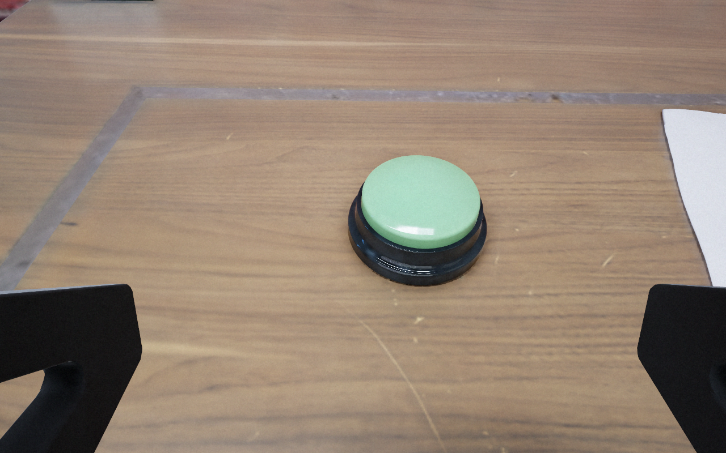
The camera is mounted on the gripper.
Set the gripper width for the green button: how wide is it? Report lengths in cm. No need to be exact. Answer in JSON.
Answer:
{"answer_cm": 8}
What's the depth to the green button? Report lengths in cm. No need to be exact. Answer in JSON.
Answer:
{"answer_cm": 23}
